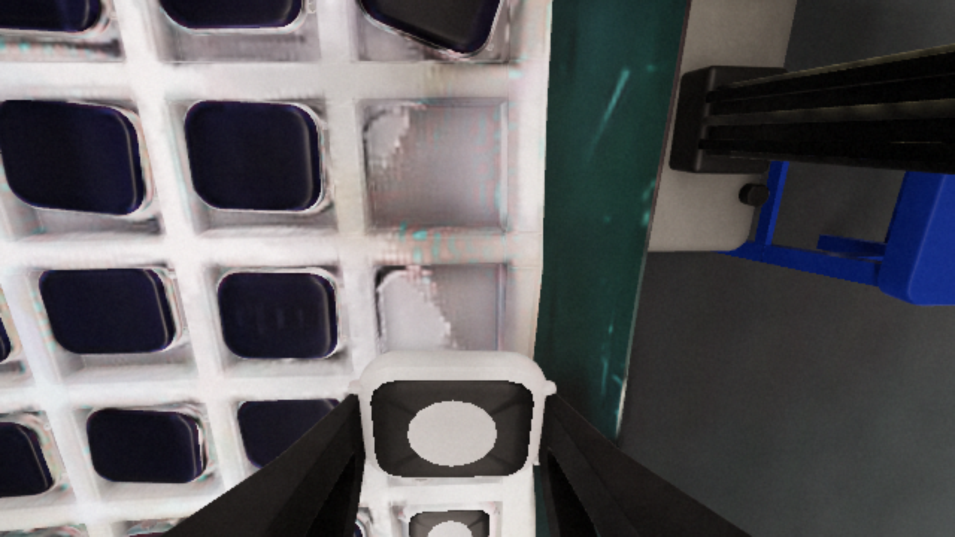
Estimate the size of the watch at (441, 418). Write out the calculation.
Actual size ≈ 4.3 cm
Edges: (361, 418), (542, 418)
Size in pixels = 542 − 361 = 181 px
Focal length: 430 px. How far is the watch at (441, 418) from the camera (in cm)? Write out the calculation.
Distance from the camera = focal length × actual size / size in pixels = 430 × 4.3 / 181 = 10.2 cm
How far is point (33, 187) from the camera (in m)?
0.145
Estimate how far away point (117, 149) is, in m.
0.144
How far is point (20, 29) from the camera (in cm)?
13.3
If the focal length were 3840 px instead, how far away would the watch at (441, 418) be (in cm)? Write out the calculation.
Distance from the camera = focal length × actual size / size in pixels = 3840 × 4.3 / 181 = 91.2 cm
